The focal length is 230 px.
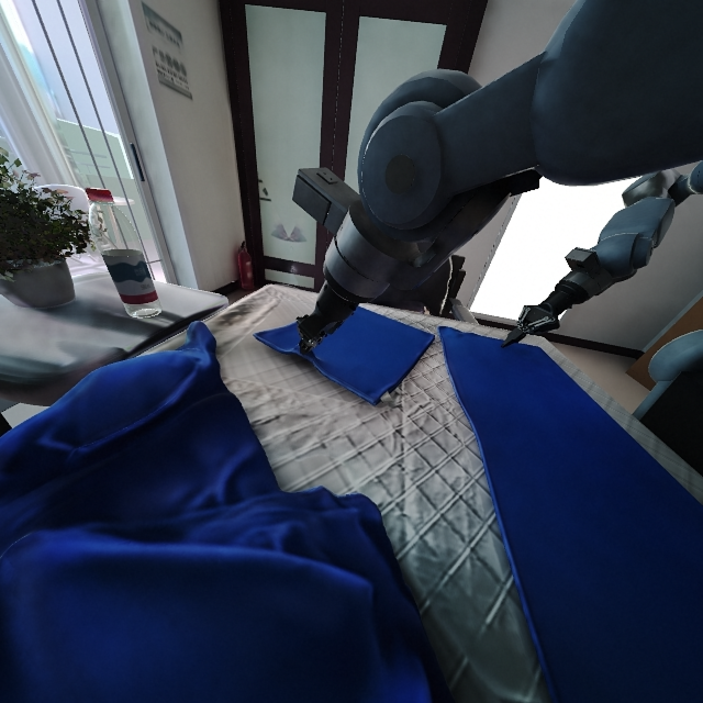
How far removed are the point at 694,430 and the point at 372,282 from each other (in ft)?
2.12

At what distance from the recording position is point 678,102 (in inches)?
3.12

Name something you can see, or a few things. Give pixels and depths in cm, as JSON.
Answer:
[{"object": "clear water bottle", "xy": [130, 289], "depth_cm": 45.5}, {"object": "potted plant", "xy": [41, 283], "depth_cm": 45.3}, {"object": "folded blue towel", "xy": [352, 349], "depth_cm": 48.0}]

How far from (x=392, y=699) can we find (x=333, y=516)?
10.8 cm

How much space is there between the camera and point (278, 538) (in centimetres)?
17.9

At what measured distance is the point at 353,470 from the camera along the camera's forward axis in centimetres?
27.8

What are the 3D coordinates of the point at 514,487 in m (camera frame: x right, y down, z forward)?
(0.204, 0.170, 0.284)

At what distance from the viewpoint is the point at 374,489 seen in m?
0.26

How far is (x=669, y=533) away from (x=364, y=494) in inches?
14.06

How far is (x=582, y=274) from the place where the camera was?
0.51 metres

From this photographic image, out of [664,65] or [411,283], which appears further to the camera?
[411,283]

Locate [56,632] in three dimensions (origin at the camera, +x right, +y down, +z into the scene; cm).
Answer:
(-14.9, 14.2, 11.4)

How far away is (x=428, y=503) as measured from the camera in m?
0.26

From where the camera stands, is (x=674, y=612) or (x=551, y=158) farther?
(x=674, y=612)

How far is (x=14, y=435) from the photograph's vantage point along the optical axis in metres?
0.19

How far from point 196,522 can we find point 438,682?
190 mm

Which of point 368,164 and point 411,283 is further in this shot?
point 411,283

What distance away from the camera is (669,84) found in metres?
0.08
